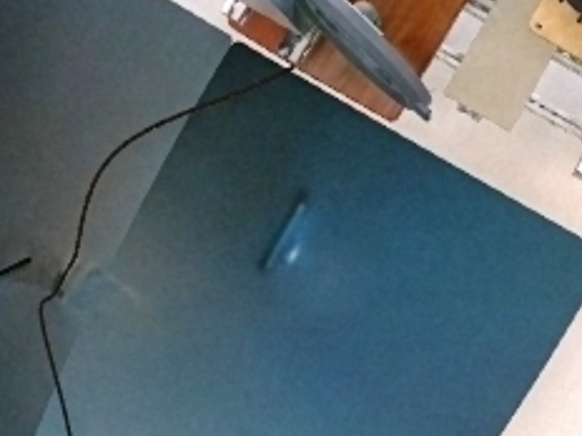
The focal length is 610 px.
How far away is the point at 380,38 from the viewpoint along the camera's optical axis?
0.60 meters

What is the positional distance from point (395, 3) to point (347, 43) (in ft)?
0.59

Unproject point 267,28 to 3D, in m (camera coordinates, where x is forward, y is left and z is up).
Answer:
(0.958, 0.044, 0.302)

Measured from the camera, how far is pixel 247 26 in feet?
3.17

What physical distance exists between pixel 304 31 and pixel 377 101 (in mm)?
155

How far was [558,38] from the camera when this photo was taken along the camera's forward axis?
0.76 m

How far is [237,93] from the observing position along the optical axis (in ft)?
5.67

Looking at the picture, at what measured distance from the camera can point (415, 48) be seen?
0.90 metres

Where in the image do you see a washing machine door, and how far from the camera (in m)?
(377, 53), 0.607 m

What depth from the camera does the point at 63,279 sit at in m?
1.91

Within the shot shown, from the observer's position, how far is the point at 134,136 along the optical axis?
5.963 ft

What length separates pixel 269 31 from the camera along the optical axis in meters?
0.96

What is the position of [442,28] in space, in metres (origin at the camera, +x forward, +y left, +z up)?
(0.885, -0.230, 0.290)
